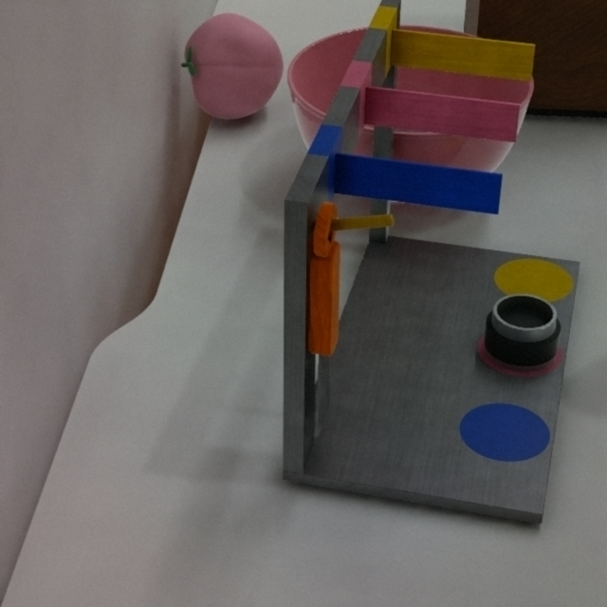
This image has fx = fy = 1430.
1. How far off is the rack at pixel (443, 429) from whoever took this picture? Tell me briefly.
Around 69.9 cm.
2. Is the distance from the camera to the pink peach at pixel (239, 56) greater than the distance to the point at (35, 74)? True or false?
True.
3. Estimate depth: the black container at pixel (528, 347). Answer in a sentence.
It's roughly 72.7 cm from the lens.
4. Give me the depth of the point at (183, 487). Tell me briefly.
Close to 67.5 cm.
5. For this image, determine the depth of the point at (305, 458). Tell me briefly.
Estimated at 67.2 cm.
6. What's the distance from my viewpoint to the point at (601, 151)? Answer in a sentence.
It's 94.8 cm away.
